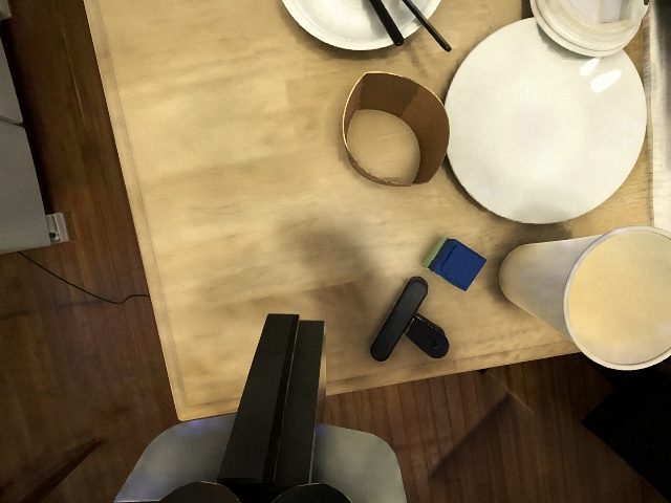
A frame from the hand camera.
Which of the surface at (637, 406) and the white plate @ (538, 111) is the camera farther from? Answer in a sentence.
Of the pair the surface at (637, 406) and the white plate @ (538, 111), the one farther out is the surface at (637, 406).
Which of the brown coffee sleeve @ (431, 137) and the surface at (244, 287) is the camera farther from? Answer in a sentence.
Of the pair the brown coffee sleeve @ (431, 137) and the surface at (244, 287), the one farther out is the surface at (244, 287).
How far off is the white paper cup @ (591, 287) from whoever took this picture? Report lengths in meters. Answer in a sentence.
The white paper cup @ (591, 287) has a depth from the camera of 0.279 metres.
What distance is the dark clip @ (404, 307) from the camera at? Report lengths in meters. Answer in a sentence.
As far as I can tell, the dark clip @ (404, 307) is 0.303 metres from the camera.
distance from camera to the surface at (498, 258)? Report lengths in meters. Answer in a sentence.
Seen from the camera, the surface at (498, 258) lies at a depth of 0.314 metres.
